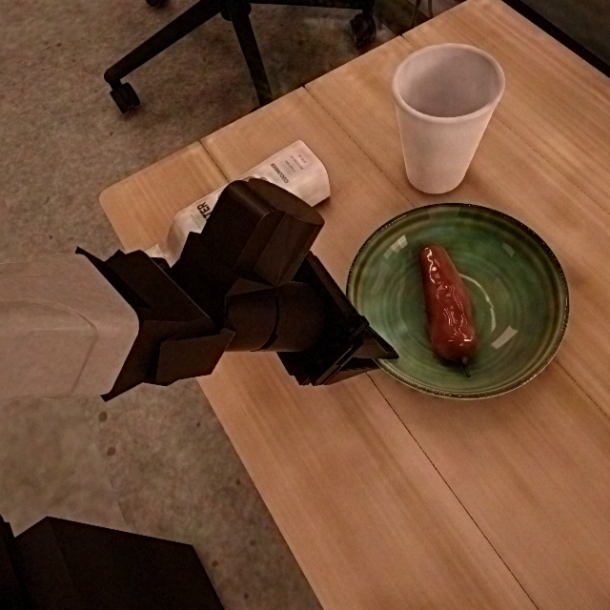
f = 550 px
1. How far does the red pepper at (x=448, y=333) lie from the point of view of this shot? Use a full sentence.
From the lens, the red pepper at (x=448, y=333) is about 19.4 inches away.
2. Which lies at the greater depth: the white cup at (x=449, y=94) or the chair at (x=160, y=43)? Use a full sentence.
Of the two, the white cup at (x=449, y=94) and the chair at (x=160, y=43), the farther is the chair.
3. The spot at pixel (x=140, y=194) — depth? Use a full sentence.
The spot at pixel (x=140, y=194) is at a depth of 26.4 inches.
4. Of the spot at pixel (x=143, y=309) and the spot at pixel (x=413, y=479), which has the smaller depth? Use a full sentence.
Of the spot at pixel (x=143, y=309) and the spot at pixel (x=413, y=479), the shallower in depth is the spot at pixel (x=143, y=309).
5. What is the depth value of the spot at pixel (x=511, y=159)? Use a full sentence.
The image puts the spot at pixel (x=511, y=159) at a depth of 24.6 inches.
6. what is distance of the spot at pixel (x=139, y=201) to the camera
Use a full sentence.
The distance from the camera to the spot at pixel (x=139, y=201) comes out to 26.2 inches.
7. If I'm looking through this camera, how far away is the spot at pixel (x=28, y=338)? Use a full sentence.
The spot at pixel (x=28, y=338) appears at a camera distance of 9.4 inches.
